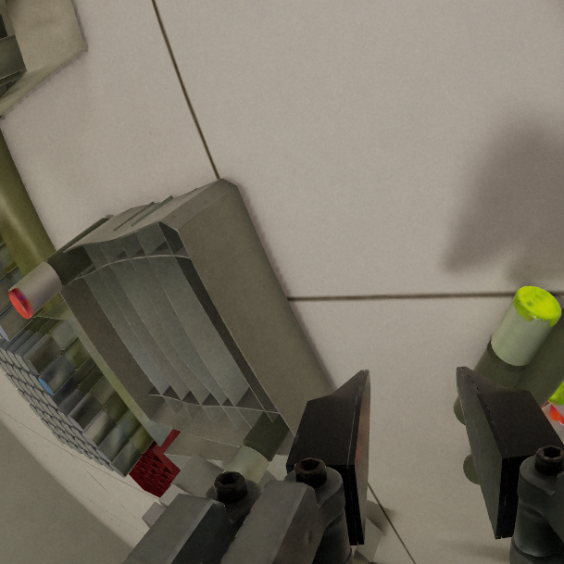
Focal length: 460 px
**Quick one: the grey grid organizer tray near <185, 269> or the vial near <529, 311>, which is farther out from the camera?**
The grey grid organizer tray.

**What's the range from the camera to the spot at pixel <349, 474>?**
Estimated at 0.076 meters.

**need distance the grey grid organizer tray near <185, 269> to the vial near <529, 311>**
Somewhere around 0.151 meters.

